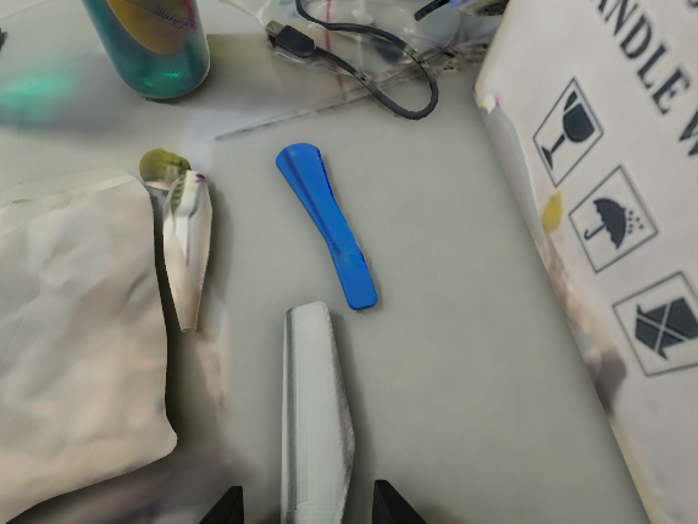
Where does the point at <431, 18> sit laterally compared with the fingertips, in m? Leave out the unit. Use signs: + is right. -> 0.057
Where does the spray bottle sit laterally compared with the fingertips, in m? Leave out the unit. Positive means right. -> -0.050
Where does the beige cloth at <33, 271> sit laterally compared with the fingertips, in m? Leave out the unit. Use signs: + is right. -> -0.090
